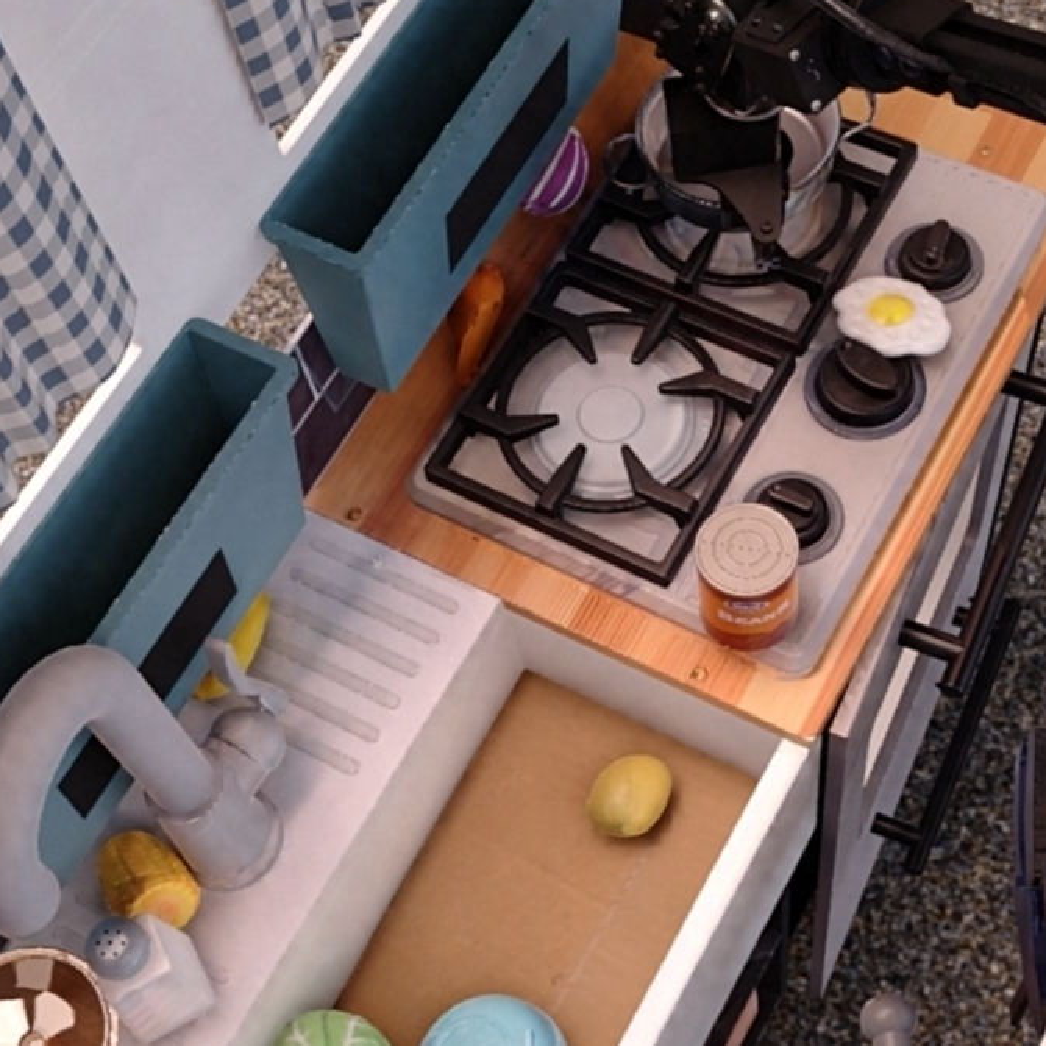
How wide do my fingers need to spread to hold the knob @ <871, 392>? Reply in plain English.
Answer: Something like 48 mm.
